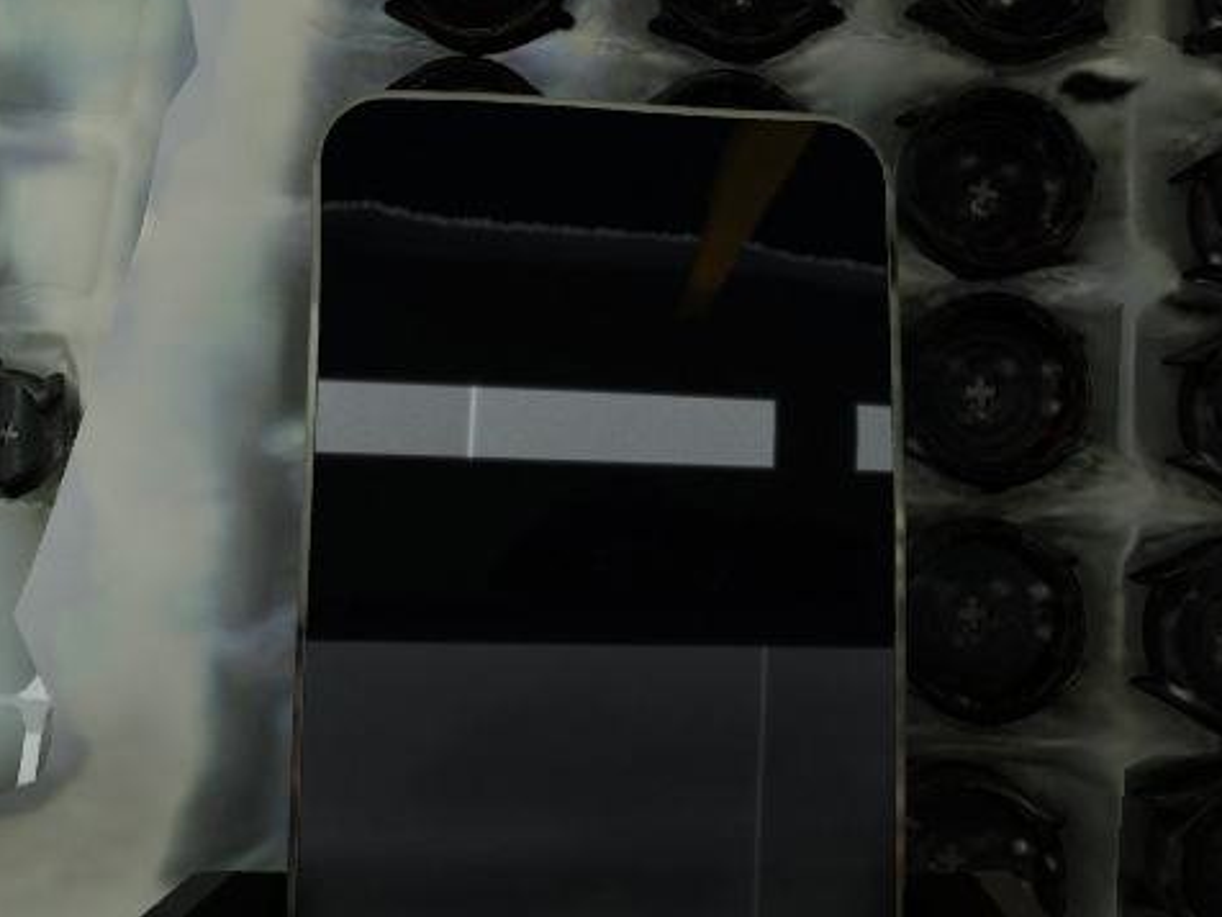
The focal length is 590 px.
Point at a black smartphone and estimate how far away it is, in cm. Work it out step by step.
Position in the image: (640, 825)
Opposite edges: (295, 669), (906, 669)
Size in the image = 906 - 295 = 611 px
Real size ≈ 7.2 cm
Distance = focal length × real size / size in the image = 590 × 7.2 / 611 = 7.0 cm
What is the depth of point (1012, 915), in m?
0.065
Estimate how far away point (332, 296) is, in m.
0.070
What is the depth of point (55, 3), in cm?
22.4
